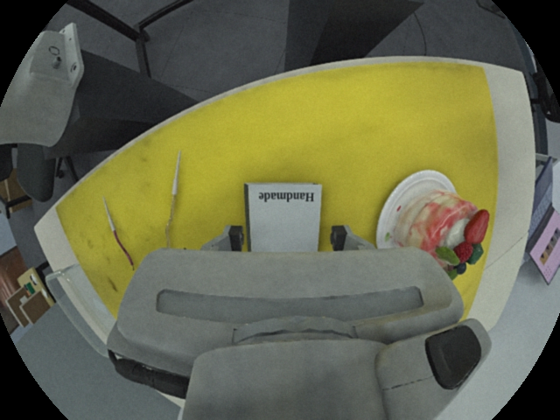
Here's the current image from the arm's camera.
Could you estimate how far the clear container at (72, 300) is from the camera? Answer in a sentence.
The depth is 252mm.
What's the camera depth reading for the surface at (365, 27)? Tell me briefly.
About 213mm from the camera.
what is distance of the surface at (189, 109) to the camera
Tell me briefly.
Somewhere near 189mm.
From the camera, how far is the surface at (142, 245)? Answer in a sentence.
The depth is 211mm.
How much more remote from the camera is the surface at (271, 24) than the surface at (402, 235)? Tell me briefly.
Looks like 567mm.
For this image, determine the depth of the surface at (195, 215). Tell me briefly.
Around 200mm.
